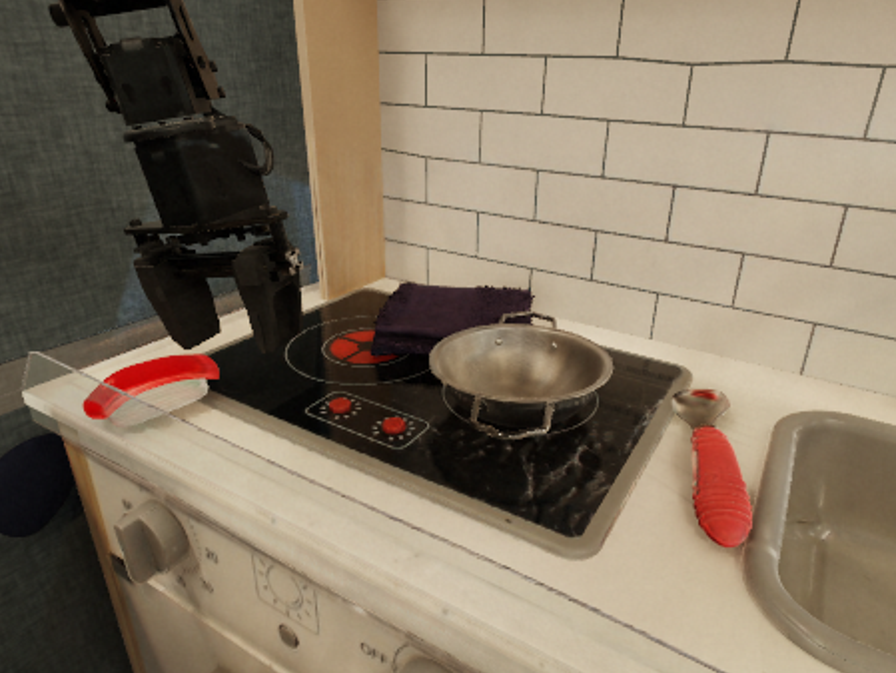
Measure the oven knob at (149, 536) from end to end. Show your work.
True size ≈ 3.9 cm
Edge pixels: (135, 506), (166, 573)
Size in the image = √((166 − 135)² + (573 − 506)²) = 74 px
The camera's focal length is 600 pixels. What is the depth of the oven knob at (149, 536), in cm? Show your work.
Depth = focal length × true size / size in the image = 600 × 3.9 / 74 = 31.6 cm
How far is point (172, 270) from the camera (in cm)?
30.5
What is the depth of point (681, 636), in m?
0.208
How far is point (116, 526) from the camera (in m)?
0.307
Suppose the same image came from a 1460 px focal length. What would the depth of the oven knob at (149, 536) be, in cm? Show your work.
Depth = focal length × true size / size in the image = 1460 × 3.9 / 74 = 76.9 cm
